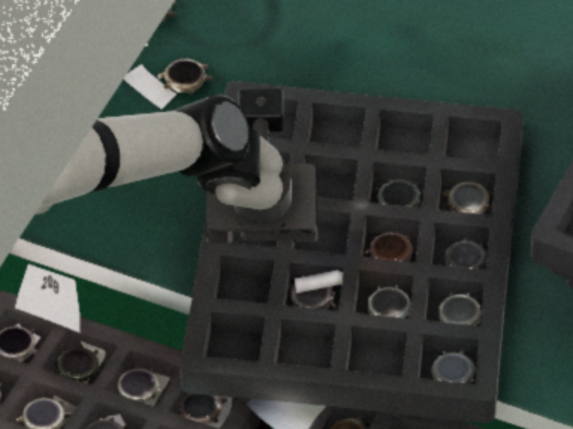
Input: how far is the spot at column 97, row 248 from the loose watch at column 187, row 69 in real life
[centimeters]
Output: Just about 24 cm.
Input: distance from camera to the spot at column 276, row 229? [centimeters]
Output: Roughly 432 cm from the viewpoint.
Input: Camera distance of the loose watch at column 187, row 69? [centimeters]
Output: That's 467 cm.
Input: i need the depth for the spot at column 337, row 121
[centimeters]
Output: That's 462 cm.
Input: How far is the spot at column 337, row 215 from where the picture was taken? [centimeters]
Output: Around 451 cm.
